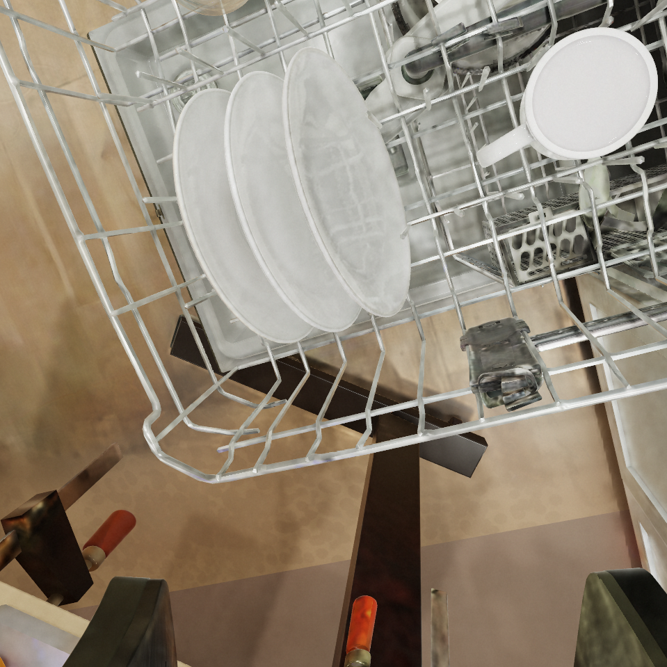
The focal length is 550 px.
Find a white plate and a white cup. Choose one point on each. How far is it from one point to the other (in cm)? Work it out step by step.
White plate: at (340, 195), depth ≈ 40.5 cm
White cup: at (602, 71), depth ≈ 36.3 cm
Gap across the image ≈ 18.7 cm
Depth gap = 40.5 − 36.3 = 4.2 cm
Straight-line distance = √(gap across the image² + depth gap²) = √(18.7² + 4.2²) = 19.2 cm
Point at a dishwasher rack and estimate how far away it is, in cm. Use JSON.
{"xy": [422, 71], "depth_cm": 46.4}
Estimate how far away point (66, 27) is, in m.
1.083
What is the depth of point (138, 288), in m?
1.205
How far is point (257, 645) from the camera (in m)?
1.411
